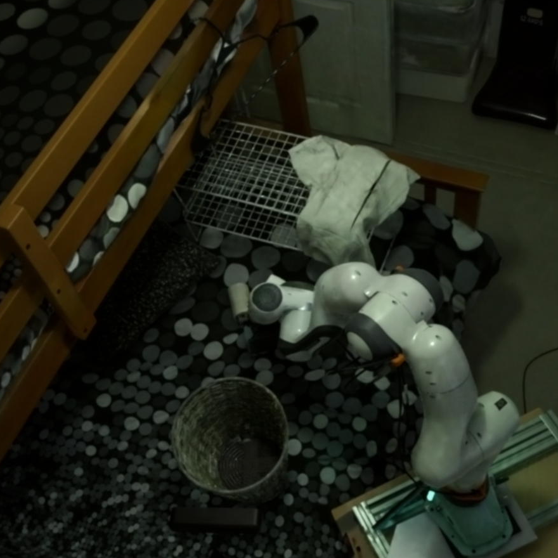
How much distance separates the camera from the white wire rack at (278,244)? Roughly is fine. About 2.3 m.
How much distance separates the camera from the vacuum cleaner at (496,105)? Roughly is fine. About 3.6 m.
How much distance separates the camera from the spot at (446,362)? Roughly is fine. About 1.5 m.
